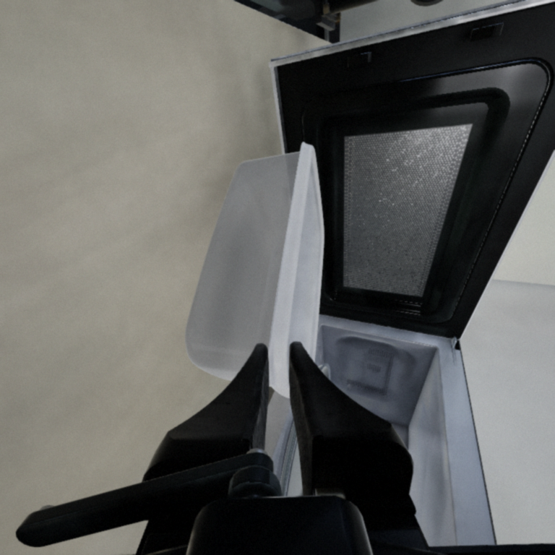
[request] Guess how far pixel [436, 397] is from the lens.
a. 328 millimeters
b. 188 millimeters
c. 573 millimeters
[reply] a
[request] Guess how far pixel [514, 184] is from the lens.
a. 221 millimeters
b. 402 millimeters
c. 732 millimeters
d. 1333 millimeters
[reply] a
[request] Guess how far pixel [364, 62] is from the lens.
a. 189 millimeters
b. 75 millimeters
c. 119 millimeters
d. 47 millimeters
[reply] a
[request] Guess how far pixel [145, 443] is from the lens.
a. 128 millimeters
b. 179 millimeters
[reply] b
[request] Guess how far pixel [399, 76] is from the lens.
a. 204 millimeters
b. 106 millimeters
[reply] a
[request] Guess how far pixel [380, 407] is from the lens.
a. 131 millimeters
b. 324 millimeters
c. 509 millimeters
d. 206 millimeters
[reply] c
